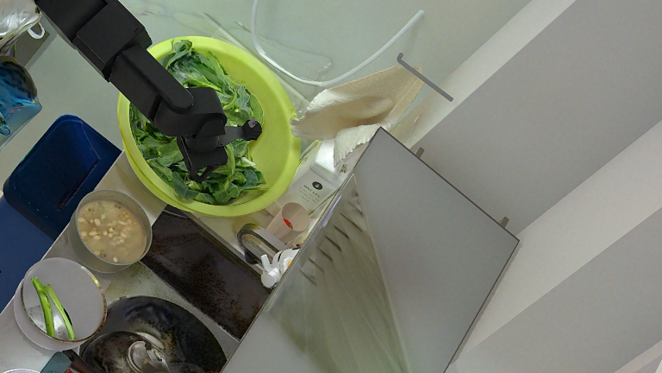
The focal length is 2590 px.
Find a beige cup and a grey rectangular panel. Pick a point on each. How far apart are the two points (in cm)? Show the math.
Beige cup: pixel (301, 216), depth: about 469.2 cm
Grey rectangular panel: pixel (360, 277), depth: about 412.4 cm
Gap across the image: about 13.6 cm
Depth gap = 469.2 - 412.4 = 56.8 cm
Total distance = sqrt(gap across the image^2 + depth gap^2) = sqrt(13.6^2 + 56.8^2) = 58.4 cm
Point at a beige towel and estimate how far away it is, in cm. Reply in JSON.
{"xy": [360, 118], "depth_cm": 454.7}
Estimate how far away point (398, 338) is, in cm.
410.7
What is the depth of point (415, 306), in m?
4.152
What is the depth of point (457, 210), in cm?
428.5
